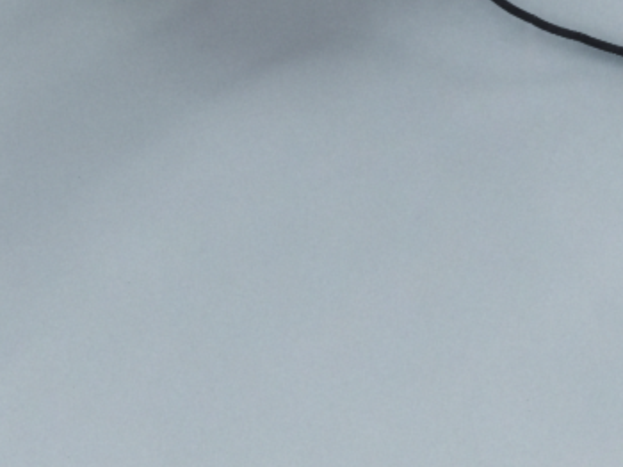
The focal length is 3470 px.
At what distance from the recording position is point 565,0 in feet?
6.883

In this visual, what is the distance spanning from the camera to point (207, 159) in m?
2.018

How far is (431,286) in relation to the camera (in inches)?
80.13

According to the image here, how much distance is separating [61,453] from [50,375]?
4.5 centimetres

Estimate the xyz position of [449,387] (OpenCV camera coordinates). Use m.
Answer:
(0.080, 0.090, 2.024)

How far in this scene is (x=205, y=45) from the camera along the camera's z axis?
2.033 meters

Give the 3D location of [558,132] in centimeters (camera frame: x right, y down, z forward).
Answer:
(14.8, -6.0, 207.7)

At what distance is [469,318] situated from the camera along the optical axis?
203.7cm

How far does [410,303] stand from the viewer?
2.029m

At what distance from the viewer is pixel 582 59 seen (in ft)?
6.864

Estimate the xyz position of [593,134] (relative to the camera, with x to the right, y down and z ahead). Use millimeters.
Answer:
(169, -59, 2083)

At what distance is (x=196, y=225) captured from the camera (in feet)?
6.586

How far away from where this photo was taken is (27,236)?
1981 mm
